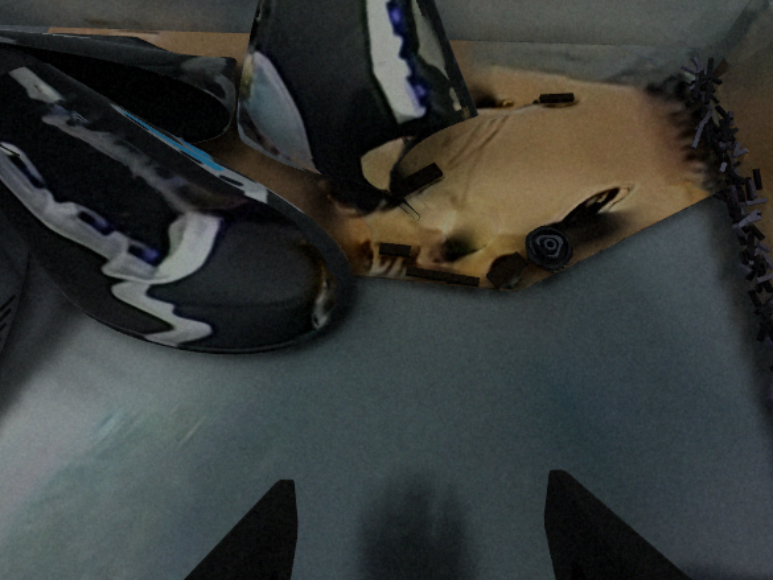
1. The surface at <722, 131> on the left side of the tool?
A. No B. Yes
A
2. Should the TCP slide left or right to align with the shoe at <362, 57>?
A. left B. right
A
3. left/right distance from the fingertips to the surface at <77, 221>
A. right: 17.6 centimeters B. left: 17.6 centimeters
B
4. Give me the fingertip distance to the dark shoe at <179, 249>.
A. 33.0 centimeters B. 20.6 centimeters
B
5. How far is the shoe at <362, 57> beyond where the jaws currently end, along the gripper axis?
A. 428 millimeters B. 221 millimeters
B
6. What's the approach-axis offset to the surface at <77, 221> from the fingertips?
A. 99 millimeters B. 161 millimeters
B
